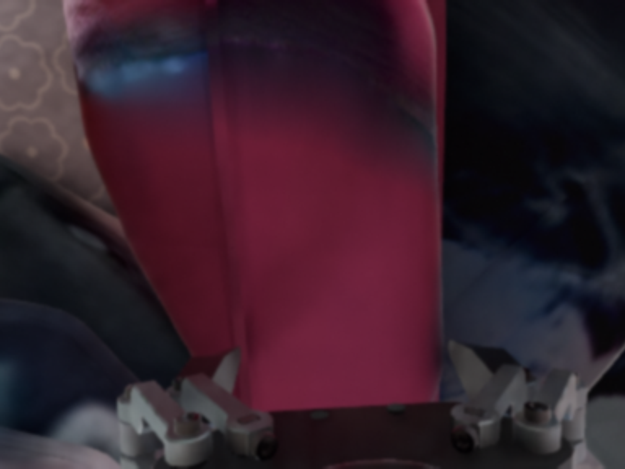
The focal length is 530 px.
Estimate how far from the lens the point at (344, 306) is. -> 20.1 centimeters
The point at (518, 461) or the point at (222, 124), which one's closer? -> the point at (518, 461)
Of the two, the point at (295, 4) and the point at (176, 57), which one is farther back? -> the point at (176, 57)
